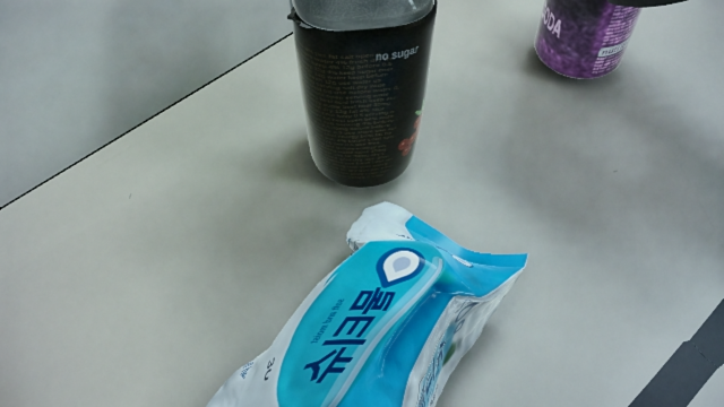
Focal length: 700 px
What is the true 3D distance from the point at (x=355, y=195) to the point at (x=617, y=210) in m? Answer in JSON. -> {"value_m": 0.144}
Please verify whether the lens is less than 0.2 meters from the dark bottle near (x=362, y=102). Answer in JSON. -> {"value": false}
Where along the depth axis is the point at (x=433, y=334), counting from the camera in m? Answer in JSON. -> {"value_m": 0.291}
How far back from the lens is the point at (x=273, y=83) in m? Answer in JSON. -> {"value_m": 0.446}
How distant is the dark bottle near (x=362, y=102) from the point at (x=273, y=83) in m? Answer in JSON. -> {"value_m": 0.128}
